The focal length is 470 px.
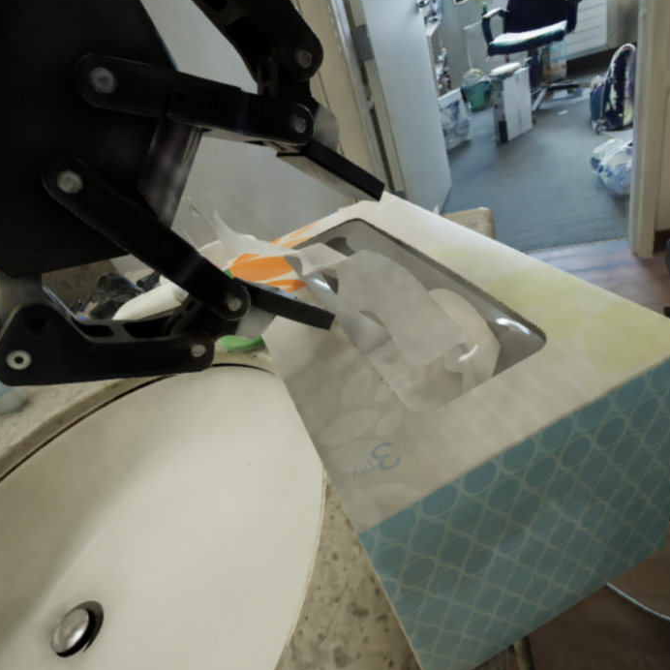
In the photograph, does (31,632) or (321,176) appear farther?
(31,632)

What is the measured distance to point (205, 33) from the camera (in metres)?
1.040

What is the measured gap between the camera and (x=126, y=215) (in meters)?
0.125

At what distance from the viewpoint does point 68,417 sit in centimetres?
46.8

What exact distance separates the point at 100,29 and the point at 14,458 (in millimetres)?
448

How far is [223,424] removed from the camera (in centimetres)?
49.9

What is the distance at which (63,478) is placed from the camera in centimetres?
49.1

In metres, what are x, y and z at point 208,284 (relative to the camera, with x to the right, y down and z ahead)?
(-0.039, -0.016, 0.148)

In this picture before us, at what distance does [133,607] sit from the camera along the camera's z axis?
42.7cm

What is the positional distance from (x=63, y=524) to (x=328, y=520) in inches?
14.43

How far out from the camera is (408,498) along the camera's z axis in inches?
5.03

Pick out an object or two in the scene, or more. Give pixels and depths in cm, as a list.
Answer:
- white tissue (411,331): 15.8 cm
- basin drain stopper (68,635): 42.4 cm

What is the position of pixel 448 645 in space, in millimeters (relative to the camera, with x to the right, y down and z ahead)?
(42, 115, 174)

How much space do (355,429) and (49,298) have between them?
0.323ft

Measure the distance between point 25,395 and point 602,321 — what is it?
55.4 cm

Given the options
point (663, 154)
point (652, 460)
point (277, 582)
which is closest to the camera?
point (652, 460)

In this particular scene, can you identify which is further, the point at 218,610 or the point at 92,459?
the point at 92,459

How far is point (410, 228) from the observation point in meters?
0.255
